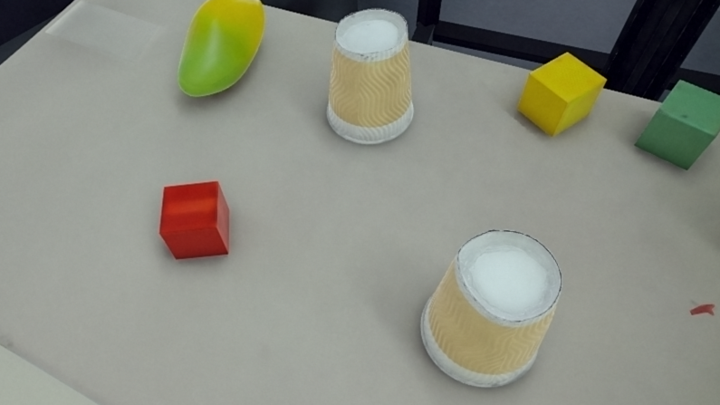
(1) What is the real-world size of the paper cup at x=381, y=43 at its longest?
A: 0.101 meters B: 0.068 meters
Solution: A
(2) Quick one: is the paper cup at x=381, y=43 under 0.11 meters wide?
A: Yes B: No
Solution: A
(3) Which one is more in the foreground, the yellow green mango at x=240, y=22 or the paper cup at x=381, y=43?
A: the yellow green mango B: the paper cup
Solution: B
(4) How far is it from the yellow block at x=546, y=100 over to the yellow green mango at x=240, y=22?
A: 0.505 meters B: 0.255 meters C: 1.980 meters D: 1.000 meters
Solution: B
(5) Measure the red block at x=197, y=230 to the green block at x=693, y=120, straight line.
A: 0.153 meters B: 0.345 meters C: 0.229 meters
Solution: B
